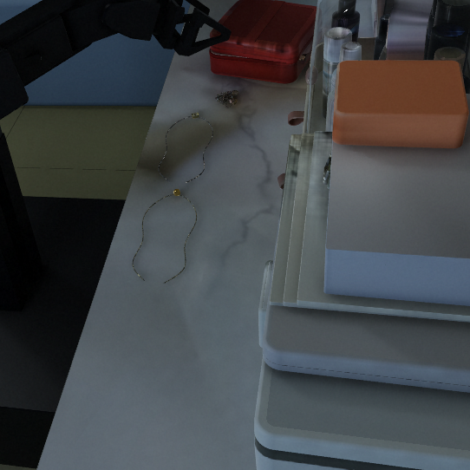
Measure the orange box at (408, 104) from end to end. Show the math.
Real span ≈ 9.5 cm
Opposite edges: (334, 104), (467, 104)
Apparent span = 467 - 334 = 133 px
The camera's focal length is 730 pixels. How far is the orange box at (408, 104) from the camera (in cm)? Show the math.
Distance = focal length * real span / apparent span = 730 * 9.5 / 133 = 52.1 cm
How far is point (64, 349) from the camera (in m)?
1.421
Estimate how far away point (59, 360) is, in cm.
140.3
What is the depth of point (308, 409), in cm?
47.9
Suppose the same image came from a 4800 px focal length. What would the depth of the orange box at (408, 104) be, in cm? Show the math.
Distance = focal length * real span / apparent span = 4800 * 9.5 / 133 = 342.9 cm
